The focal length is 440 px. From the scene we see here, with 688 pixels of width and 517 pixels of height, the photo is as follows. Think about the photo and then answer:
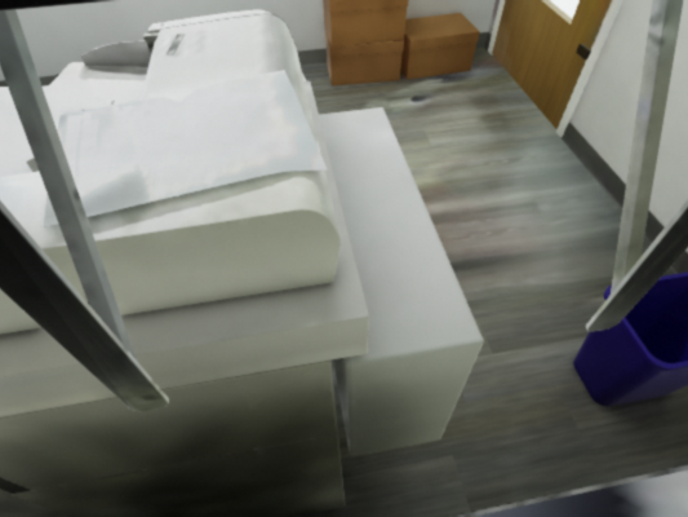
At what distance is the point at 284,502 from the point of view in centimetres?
104.7

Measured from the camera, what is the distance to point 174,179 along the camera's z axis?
0.432 meters

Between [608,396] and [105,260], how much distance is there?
150.4 cm

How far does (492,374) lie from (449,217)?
30.15 inches

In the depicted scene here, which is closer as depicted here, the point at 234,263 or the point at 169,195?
the point at 169,195

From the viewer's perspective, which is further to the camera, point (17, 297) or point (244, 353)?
point (244, 353)

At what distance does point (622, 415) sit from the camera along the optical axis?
142.9cm

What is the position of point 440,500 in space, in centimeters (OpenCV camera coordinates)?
(28.3, 70.8, 127.8)

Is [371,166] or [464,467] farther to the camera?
[464,467]

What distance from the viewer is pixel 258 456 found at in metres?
0.765

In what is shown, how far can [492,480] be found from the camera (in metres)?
1.311

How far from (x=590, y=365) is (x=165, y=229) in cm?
146.4

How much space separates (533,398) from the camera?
1.468 m

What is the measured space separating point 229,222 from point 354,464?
115.3 centimetres

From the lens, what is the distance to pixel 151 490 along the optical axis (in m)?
0.804

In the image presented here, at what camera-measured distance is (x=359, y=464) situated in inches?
52.86

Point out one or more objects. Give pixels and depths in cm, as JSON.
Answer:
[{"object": "white paper", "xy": [115, 169], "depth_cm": 44.5}]

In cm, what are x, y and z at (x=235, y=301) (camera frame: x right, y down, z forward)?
(-12.5, 4.9, 49.9)
